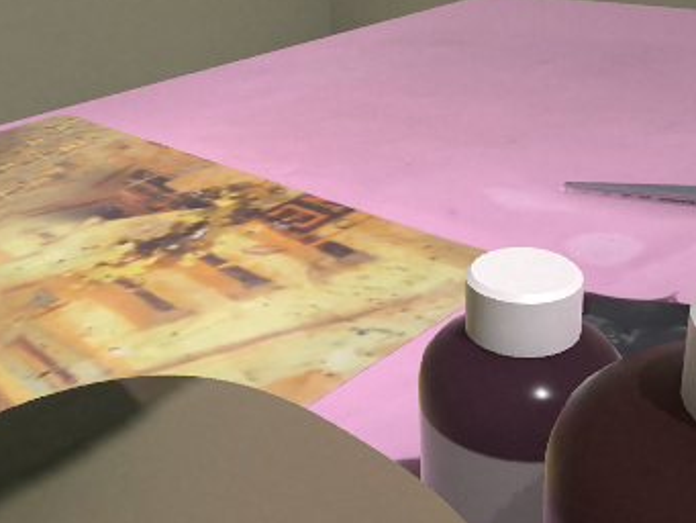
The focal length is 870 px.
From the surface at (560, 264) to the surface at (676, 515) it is 2.6 inches.
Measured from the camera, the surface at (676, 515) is 3.3 inches away.
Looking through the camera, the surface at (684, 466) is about 3.4 inches away.
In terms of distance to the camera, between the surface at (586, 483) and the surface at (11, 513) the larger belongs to the surface at (11, 513).
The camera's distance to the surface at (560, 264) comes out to 5.7 inches.
